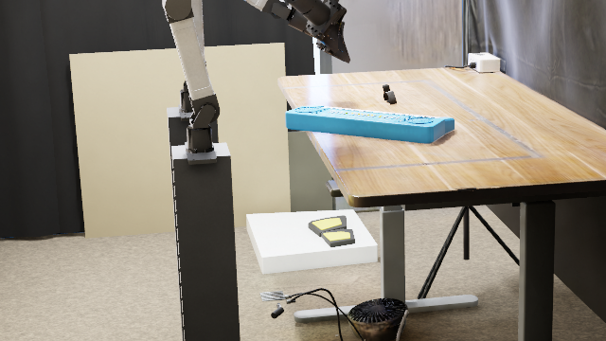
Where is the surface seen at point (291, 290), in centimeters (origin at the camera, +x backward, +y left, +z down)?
(-423.6, 4.5, 45.6)

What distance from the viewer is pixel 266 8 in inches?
124.48

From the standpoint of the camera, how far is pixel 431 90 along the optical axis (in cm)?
341.8

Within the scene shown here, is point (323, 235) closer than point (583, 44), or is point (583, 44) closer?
point (583, 44)

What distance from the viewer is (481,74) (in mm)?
3657

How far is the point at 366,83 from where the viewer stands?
3562mm

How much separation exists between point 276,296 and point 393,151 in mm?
708

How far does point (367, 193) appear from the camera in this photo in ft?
7.677

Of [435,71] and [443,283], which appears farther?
[443,283]

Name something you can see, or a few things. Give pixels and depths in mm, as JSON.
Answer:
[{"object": "white power outlet box", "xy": [490, 62], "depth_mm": 3665}, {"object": "blue keyboard", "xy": [336, 120], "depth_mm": 2873}, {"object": "white rectangular slab", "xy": [300, 250], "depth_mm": 4460}]

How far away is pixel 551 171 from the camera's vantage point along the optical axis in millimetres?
2458

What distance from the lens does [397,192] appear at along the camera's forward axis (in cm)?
233.9

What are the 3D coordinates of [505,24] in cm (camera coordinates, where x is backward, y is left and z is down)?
(-366.2, -66.5, -48.1)

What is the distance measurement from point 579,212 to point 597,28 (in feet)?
1.641

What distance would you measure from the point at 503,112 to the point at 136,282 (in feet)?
6.134

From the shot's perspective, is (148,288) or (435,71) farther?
(148,288)

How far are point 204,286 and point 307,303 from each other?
1.354m

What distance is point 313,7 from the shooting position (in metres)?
2.715
